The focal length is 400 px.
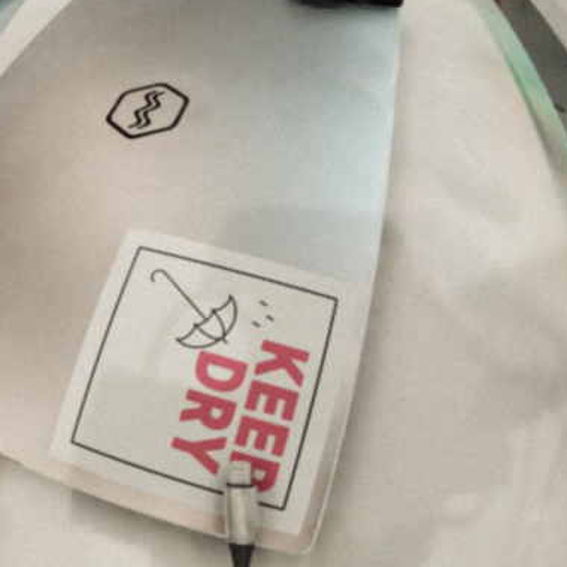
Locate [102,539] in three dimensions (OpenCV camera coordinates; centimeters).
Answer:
(-6.9, 9.7, 12.0)

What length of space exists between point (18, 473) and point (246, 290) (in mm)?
121

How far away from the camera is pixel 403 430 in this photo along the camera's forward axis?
149 mm

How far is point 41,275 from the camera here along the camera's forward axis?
13.5cm

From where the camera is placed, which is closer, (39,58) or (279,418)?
(279,418)

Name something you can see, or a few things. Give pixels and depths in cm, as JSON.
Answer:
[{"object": "silver laptop", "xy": [114, 340], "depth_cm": 12.9}, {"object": "charging plug", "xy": [242, 487], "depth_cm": 10.8}]

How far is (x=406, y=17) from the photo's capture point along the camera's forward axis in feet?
0.874

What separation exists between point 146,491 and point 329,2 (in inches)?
11.40

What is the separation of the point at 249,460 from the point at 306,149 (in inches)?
4.96

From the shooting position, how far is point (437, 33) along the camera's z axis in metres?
0.262

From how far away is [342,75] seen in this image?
7.54 inches

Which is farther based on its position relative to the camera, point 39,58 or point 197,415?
point 39,58

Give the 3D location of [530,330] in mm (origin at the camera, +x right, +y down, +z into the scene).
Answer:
(123, 19, 173)

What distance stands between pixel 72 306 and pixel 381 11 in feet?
0.853

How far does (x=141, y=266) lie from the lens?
140 mm

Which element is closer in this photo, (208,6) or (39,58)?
(39,58)

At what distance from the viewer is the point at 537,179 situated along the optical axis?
0.213 metres

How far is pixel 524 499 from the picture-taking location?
14.2 centimetres
